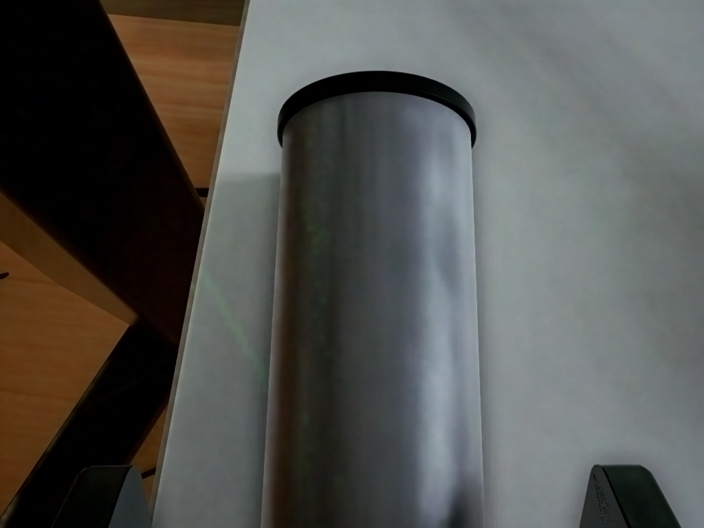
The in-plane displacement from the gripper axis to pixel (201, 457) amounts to 27 mm left and 11 mm down.
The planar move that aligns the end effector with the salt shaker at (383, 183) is 3 mm right and 37 mm up.
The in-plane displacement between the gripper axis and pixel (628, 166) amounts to 52 mm right and 27 mm up.
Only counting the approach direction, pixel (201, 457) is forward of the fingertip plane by 19 mm.
